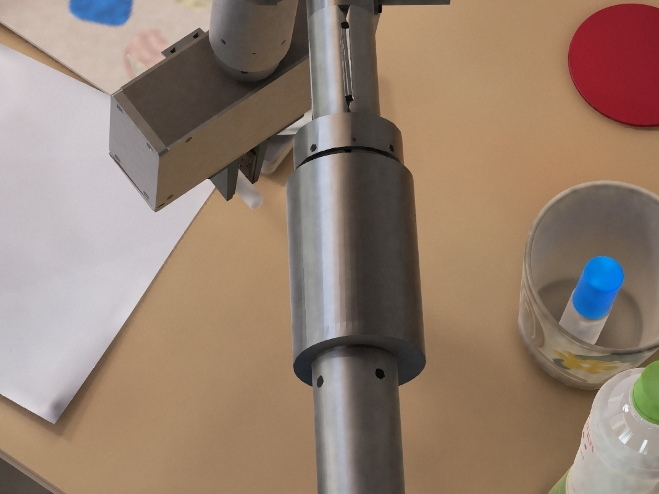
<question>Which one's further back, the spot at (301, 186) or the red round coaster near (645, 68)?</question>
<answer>the red round coaster near (645, 68)</answer>
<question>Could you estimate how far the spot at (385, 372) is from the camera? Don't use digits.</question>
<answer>one hundred seventeen centimetres</answer>
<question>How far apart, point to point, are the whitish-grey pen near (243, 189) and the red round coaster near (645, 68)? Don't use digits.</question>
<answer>thirty-two centimetres</answer>
